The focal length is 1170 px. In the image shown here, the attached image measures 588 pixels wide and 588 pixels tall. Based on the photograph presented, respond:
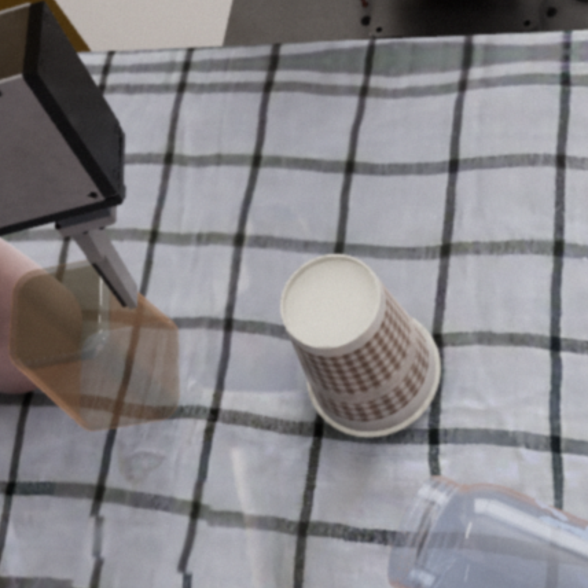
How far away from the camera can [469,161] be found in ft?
2.22

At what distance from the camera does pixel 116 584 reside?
628mm

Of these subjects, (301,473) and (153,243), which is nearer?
(301,473)

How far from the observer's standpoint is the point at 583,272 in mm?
627

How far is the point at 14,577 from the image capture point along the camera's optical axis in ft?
2.12

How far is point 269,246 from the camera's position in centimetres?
69.0

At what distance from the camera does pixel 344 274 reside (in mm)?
563

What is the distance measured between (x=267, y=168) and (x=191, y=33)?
111.2 cm

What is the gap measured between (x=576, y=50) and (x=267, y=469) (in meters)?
0.30

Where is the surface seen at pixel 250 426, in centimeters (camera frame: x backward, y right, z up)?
(-64.5, -2.4, -7.3)

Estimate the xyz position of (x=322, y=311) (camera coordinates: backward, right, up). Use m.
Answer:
(-0.558, 0.013, -0.008)

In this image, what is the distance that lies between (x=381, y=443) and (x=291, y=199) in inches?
6.41

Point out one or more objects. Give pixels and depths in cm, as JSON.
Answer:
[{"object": "clear square cup", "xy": [139, 351], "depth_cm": 62.0}, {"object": "brown checked paper cup", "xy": [340, 300], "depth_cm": 55.8}]

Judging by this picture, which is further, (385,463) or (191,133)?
(191,133)

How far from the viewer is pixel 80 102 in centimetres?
47.5

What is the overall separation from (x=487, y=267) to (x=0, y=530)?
309mm

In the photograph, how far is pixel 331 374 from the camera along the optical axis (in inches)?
22.33

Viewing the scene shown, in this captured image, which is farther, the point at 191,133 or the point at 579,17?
the point at 579,17
